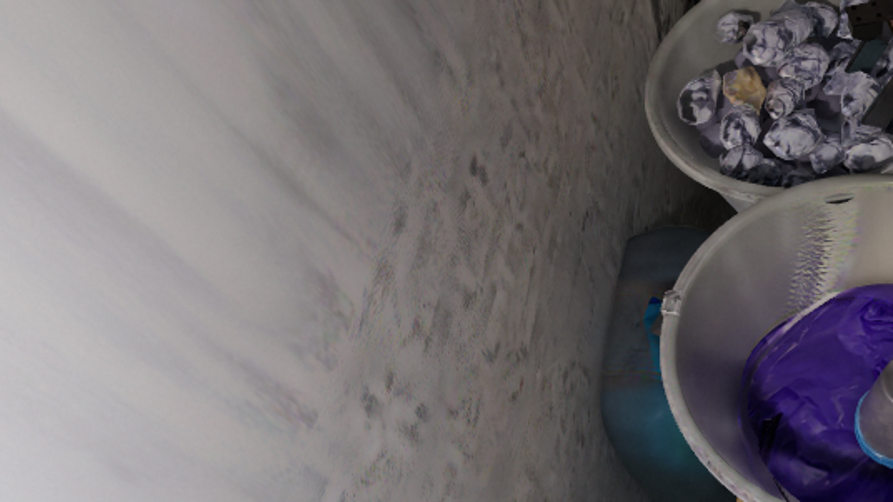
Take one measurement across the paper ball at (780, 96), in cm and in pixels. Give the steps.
True size ~ 4.0 cm
Edges: (768, 110), (797, 80)
Size in the image = sqrt((797 - 768)**2 + (110 - 80)**2) = 42 px
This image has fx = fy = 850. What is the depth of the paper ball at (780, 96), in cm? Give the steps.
Distance = focal length * true size / size in the image = 850 * 4.0 / 42 = 81.0 cm
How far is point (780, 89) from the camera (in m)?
0.830
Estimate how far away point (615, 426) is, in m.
1.014
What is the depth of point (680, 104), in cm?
89.0
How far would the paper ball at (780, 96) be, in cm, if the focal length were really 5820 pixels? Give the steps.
Distance = focal length * true size / size in the image = 5820 * 4.0 / 42 = 554.3 cm
